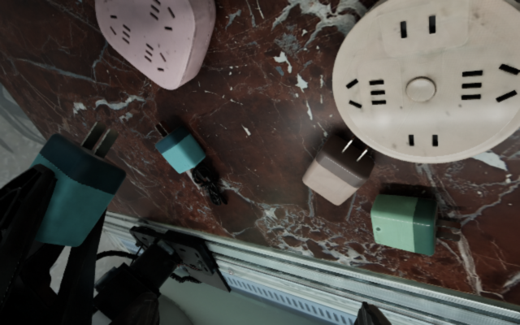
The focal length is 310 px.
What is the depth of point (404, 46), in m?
0.159
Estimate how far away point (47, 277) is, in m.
0.184
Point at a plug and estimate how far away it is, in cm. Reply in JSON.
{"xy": [339, 162], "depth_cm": 23.1}
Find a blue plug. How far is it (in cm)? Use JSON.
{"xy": [83, 167], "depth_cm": 14.3}
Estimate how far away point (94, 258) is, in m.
0.164
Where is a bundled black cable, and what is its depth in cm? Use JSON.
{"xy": [198, 168], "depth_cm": 35.2}
